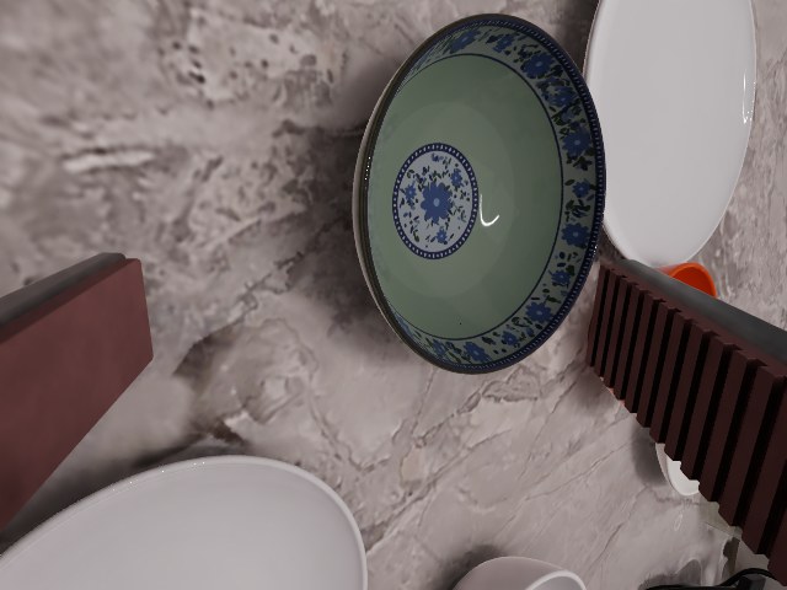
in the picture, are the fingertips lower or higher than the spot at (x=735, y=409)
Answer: Higher.
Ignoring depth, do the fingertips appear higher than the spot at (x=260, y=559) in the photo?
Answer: Yes.
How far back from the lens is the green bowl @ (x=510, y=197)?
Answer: About 28.7 cm.
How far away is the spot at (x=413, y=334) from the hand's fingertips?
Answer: About 11.9 cm.
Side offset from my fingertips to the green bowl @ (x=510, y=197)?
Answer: Right 7.7 cm.
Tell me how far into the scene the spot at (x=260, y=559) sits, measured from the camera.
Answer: About 24.0 cm.
